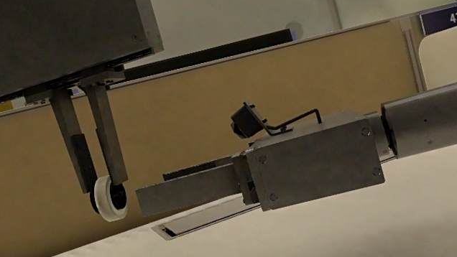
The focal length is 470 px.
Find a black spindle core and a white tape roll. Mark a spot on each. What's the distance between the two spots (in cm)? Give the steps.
Black spindle core: at (118, 203), depth ≈ 42.2 cm
White tape roll: at (100, 191), depth ≈ 40.5 cm
Offset across the image ≈ 1.8 cm
Depth offset = 42.2 − 40.5 = 1.7 cm
Straight-line distance = √(offset across the image² + depth offset²) = √(1.8² + 1.7²) = 2.5 cm
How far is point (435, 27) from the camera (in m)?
1.119
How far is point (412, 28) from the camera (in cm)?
110.3
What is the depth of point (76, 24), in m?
0.385
